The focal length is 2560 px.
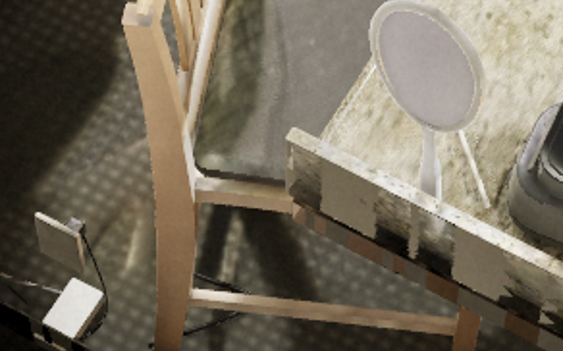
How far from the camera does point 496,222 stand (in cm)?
308.3

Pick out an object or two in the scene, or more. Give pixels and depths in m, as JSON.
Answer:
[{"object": "chair", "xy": [290, 60], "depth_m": 3.588}]

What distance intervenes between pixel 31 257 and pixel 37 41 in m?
0.406

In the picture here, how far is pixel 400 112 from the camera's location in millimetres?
3156

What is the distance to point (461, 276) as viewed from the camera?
3061mm

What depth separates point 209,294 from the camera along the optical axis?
3.829m

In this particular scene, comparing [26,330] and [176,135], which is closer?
[176,135]

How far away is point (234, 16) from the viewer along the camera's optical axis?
11.924 ft

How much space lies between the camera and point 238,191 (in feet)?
11.583

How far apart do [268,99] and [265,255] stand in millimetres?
632

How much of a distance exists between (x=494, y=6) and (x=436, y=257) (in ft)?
1.146

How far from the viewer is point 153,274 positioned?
13.552 ft

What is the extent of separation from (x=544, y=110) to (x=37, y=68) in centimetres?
144.8

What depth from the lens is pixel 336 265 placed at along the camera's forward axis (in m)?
4.137

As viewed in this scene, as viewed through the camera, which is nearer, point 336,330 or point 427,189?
point 427,189

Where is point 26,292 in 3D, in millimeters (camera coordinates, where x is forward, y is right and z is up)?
(4117, -408, -187)

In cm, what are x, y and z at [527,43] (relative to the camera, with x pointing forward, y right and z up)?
(320.2, 30.8, 16.6)

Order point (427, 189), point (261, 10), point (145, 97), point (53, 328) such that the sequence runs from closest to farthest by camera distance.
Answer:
point (427, 189)
point (145, 97)
point (261, 10)
point (53, 328)
